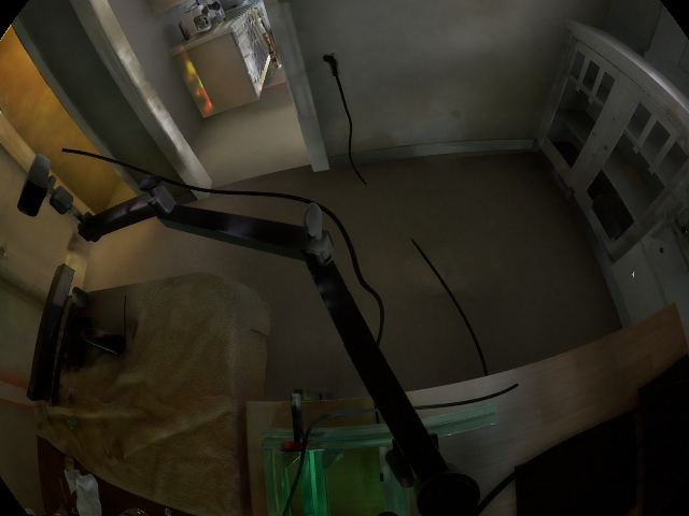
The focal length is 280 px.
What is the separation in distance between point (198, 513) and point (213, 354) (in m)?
0.381

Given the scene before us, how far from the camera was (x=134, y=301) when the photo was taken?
642 millimetres

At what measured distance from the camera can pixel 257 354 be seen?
623 mm

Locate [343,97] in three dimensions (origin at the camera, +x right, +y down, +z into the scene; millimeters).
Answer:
(-3, -882, 1368)

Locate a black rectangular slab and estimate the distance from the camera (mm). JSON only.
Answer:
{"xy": [41, 348], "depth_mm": 536}

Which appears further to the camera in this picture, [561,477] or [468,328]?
[468,328]

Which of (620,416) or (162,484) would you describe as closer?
(620,416)

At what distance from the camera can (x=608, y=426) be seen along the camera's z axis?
0.312 metres

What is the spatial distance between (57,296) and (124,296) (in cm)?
43.3

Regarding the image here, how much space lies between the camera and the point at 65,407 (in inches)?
18.52

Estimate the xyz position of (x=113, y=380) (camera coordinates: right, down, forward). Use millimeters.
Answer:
(-614, 325, 519)

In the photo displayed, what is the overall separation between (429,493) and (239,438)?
18.72 inches

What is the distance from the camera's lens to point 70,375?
53.5 centimetres

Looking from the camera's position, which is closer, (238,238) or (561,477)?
(238,238)

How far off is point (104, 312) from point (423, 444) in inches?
36.85

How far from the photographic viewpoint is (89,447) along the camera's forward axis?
1.395 ft

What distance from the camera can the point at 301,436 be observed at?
15.29 inches

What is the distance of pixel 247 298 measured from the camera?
0.679m
